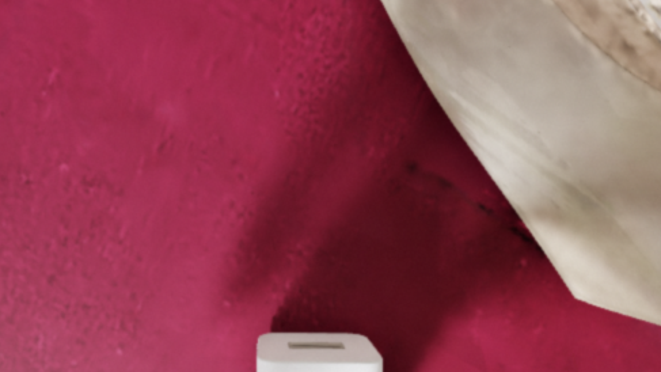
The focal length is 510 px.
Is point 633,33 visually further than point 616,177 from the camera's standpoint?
No

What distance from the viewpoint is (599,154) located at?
95mm

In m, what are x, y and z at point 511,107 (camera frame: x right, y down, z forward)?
(0.035, -0.015, 0.108)

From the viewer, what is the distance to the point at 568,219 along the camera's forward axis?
115 millimetres

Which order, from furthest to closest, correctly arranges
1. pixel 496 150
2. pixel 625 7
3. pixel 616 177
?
pixel 496 150, pixel 616 177, pixel 625 7

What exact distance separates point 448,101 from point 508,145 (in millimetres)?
20

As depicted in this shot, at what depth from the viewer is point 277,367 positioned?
0.104m

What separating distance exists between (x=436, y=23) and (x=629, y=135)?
0.046 meters

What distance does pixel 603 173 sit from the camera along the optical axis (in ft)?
0.317

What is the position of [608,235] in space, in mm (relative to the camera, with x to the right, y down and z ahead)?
(53, 10, 106)

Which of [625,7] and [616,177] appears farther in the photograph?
[616,177]

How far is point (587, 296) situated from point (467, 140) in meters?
0.046

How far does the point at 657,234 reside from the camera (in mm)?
94

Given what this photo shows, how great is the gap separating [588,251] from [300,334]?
0.067 metres

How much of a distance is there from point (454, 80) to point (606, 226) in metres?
0.043

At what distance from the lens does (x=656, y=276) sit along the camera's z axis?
0.333ft

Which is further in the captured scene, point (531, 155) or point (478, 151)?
point (478, 151)

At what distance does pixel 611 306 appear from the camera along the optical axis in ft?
0.402

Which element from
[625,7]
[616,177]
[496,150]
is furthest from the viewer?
[496,150]

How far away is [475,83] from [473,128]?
0.051ft

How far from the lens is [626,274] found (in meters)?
0.110

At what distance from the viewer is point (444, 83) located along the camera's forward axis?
0.126m

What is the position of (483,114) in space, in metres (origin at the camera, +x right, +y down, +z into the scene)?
(0.033, -0.015, 0.118)
